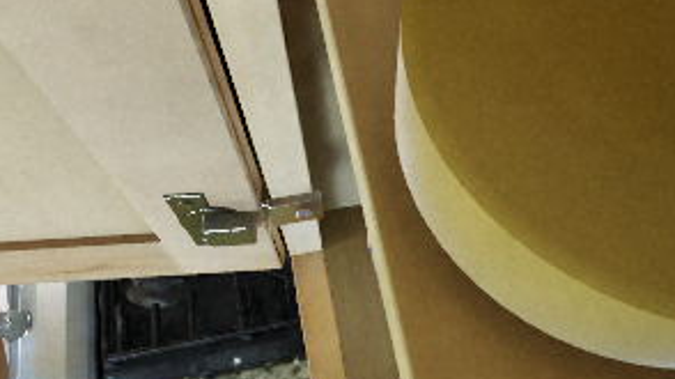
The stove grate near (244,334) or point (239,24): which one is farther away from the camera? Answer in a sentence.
The stove grate near (244,334), it's more distant.
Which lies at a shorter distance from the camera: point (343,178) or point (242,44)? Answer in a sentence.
The closer one is point (242,44).
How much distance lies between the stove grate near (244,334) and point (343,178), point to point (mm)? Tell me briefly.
529 mm
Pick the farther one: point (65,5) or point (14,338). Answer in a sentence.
Point (14,338) sits farther back.
